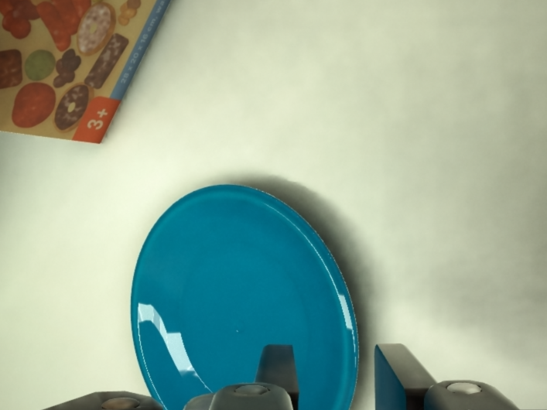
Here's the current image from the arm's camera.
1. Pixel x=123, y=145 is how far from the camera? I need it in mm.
I'd say 257 mm.
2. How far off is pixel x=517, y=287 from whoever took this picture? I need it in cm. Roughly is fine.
Maybe 16 cm.
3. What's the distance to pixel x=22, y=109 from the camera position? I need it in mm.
About 226 mm from the camera.
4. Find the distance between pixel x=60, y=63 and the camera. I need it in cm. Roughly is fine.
22 cm from the camera.
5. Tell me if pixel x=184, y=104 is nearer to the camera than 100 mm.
no
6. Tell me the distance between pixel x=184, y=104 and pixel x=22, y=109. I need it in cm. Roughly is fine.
approx 6 cm
